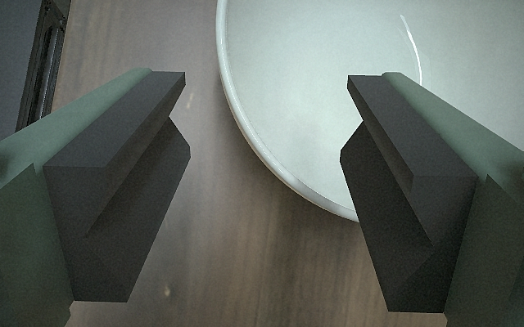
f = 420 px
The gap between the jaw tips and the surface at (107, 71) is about 13 centimeters.
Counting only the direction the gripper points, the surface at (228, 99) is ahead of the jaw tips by 5 centimeters.
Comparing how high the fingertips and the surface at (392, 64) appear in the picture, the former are lower.
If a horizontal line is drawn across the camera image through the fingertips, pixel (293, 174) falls below it.
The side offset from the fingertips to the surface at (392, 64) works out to 6 centimeters to the right.
